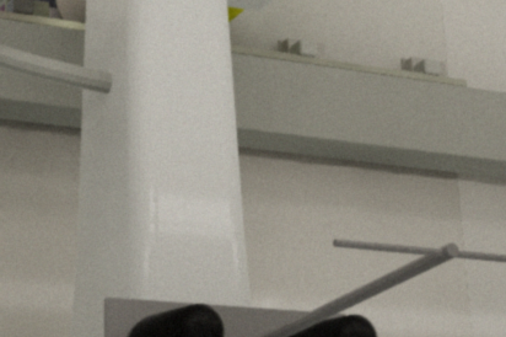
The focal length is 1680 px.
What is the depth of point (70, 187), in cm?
211.1
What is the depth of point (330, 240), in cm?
226.7
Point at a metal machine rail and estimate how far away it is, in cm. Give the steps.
Location: (428, 129)
Opposite edges: (423, 168), (436, 60)
Apparent size = sqrt((436 - 423)^2 + (168 - 60)^2) = 109 px
True size ≈ 15.3 cm
Distance = focal length * true size / apparent size = 1680 * 15.3 / 109 = 235.8 cm
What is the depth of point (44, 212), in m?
2.082
